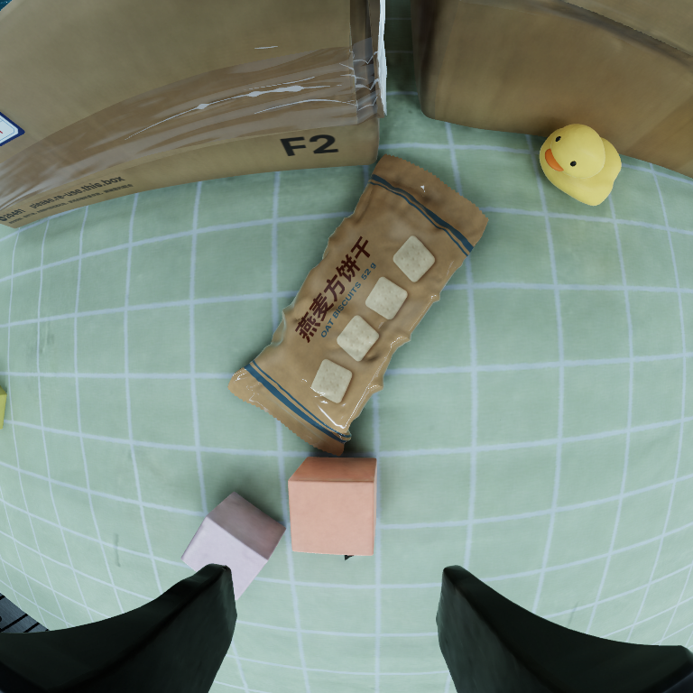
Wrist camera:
how far is it pixel (x=263, y=509) to the orange cube block at pixel (x=347, y=499)
64 mm

Which one's nearer, the pink cube block at pixel (x=231, y=541) or pixel (x=263, y=509)?
the pink cube block at pixel (x=231, y=541)

Can you tell me which is farther away, pixel (x=560, y=344) or the yellow rubber duck at pixel (x=577, y=147)?
pixel (x=560, y=344)

Tell me the distance from the camera to the brown wrapped biscuit snack at pixel (x=386, y=226).
151 mm

The brown wrapped biscuit snack at pixel (x=386, y=226) and the pink cube block at pixel (x=231, y=541): distance?
157 mm

the depth at pixel (x=450, y=53)?
110 mm

Which is farther away in this picture, the orange cube block at pixel (x=347, y=499) or pixel (x=110, y=419)?
pixel (x=110, y=419)

Of pixel (x=450, y=351) and pixel (x=352, y=37), which lies nearer to the camera?
pixel (x=352, y=37)

